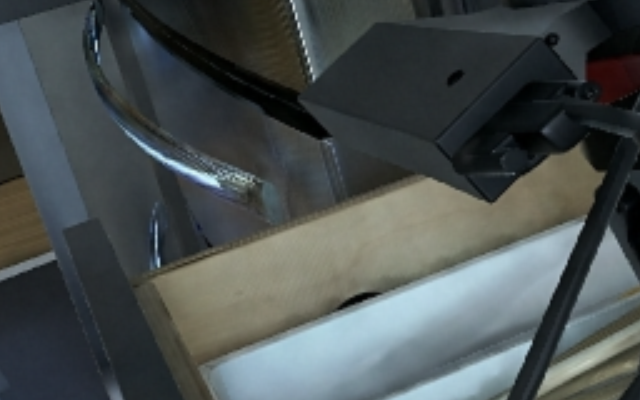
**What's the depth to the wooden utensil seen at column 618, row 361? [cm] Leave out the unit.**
53.0

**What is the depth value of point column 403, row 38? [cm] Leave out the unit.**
38.2

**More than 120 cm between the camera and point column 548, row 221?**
no

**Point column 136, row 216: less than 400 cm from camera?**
yes

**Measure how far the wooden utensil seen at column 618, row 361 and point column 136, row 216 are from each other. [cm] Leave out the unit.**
127.3

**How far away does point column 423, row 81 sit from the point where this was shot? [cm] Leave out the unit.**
33.5

